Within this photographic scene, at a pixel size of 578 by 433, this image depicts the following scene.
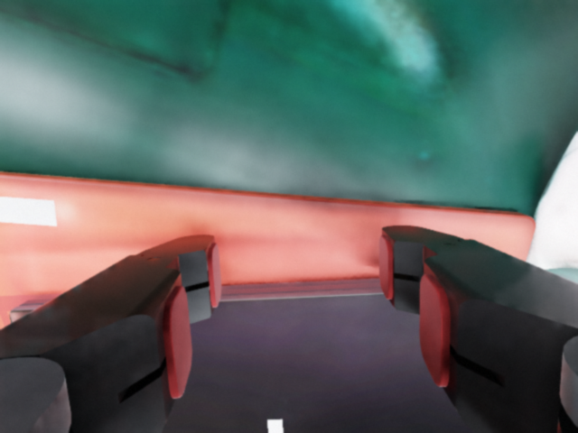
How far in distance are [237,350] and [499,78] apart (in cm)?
25.2

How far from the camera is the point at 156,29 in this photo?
7.67 inches

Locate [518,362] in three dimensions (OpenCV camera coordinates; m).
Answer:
(0.057, 0.036, 0.077)

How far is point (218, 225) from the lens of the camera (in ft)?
0.701

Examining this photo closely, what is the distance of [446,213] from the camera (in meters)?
0.212

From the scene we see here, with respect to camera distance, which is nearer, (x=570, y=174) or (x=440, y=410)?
(x=570, y=174)

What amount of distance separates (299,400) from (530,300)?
192 millimetres

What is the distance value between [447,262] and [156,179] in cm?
18.8

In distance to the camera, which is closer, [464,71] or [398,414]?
[464,71]

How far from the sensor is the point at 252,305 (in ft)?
0.674

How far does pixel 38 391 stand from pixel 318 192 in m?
0.185

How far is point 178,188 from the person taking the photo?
208mm

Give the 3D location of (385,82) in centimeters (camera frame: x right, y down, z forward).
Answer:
(6.3, -8.8, 20.3)

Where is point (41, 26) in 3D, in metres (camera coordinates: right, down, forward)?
(-0.155, -0.119, 0.194)

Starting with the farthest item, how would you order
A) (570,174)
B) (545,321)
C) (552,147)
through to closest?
(552,147) → (570,174) → (545,321)

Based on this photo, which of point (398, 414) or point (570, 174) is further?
point (398, 414)

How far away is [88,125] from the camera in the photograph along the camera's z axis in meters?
0.209

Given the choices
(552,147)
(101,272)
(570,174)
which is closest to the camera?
(101,272)

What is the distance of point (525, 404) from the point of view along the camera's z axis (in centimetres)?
7.7

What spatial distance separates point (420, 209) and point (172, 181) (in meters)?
0.172

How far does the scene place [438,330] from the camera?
9.9cm

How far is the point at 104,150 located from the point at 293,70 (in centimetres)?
13.9

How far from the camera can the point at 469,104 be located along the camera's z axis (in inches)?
8.15
